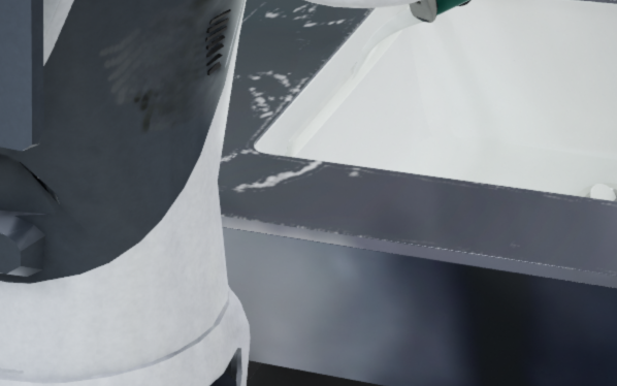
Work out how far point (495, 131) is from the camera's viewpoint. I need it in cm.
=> 207 cm
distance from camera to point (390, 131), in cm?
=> 205 cm
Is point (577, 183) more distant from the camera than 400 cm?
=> No
